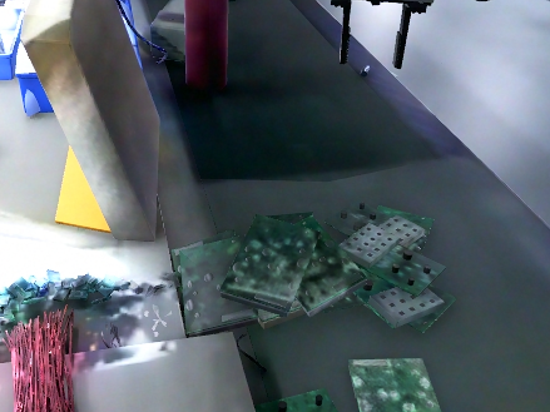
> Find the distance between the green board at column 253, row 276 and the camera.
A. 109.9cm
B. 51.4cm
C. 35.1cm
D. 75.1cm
B.
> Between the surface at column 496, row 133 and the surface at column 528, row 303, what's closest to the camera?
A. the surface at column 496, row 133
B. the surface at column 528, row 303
B.
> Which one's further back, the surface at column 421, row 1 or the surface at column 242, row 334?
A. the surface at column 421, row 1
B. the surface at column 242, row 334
A.
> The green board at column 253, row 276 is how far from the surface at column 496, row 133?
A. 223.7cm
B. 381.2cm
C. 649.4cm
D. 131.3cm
A.
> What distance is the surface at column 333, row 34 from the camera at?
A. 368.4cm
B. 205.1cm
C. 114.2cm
C.
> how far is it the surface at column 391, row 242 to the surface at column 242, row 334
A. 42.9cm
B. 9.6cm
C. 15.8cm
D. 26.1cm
C.
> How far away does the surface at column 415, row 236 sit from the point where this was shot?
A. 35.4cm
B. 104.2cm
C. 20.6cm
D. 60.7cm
D.
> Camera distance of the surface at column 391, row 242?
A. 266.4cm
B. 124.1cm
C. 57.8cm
C.
